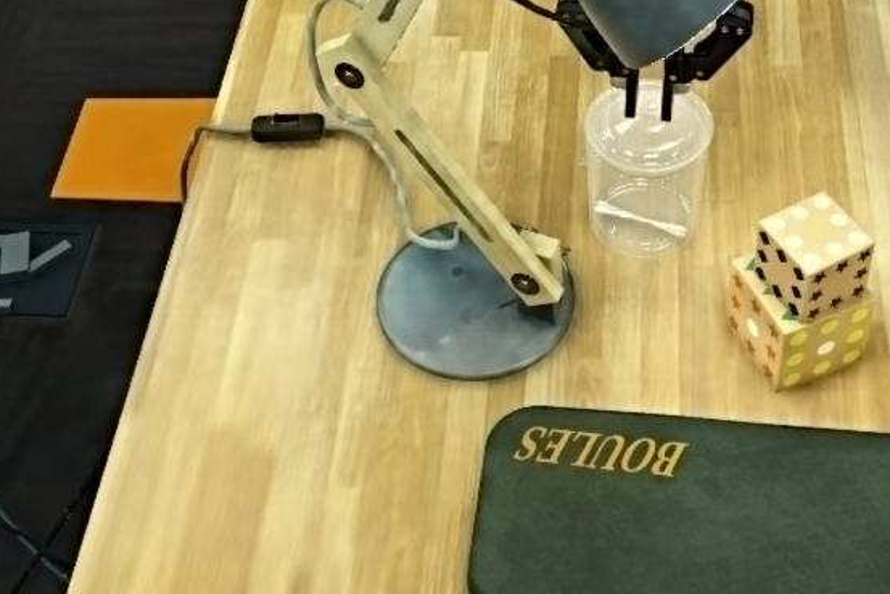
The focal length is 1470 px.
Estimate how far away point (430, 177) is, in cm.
100.2
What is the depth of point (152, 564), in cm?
98.5
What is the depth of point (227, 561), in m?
0.98
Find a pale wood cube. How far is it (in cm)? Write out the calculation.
Pixel: (773, 327)
Endpoints: (725, 309), (863, 353)
Span in the image = sqrt((863 - 725)^2 + (353 - 309)^2) = 145 px
Physical span: about 9.9 cm
Depth = focal length * physical span / span in the image = 1470 * 9.9 / 145 = 100.4 cm
